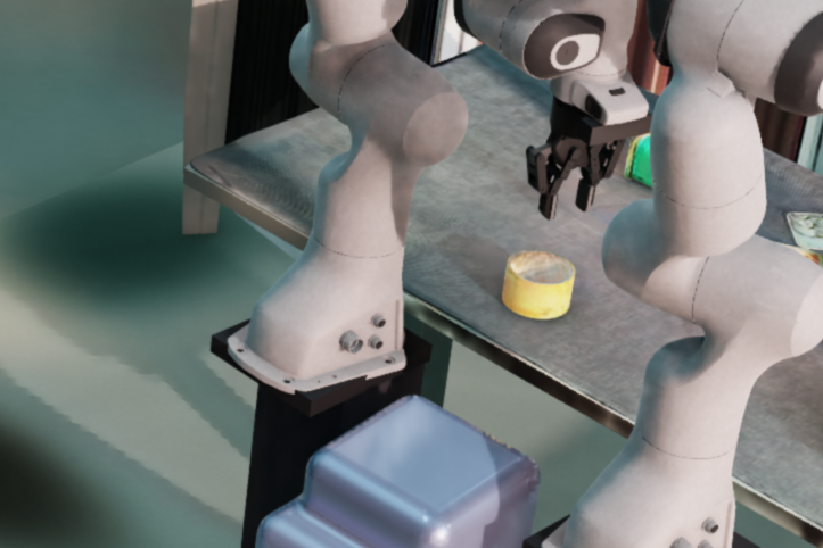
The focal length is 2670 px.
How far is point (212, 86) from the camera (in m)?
4.686
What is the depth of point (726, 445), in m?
2.828
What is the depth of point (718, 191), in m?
2.562
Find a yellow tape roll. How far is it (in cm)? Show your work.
Position in the image: (545, 289)
Edges: (504, 278), (572, 289)
Size in the image = √((572 − 504)² + (289 − 278)²) = 69 px
Real size ≈ 8.6 cm
Depth = focal length × real size ÷ size in the image = 2670 × 8.6 ÷ 69 = 332.8 cm
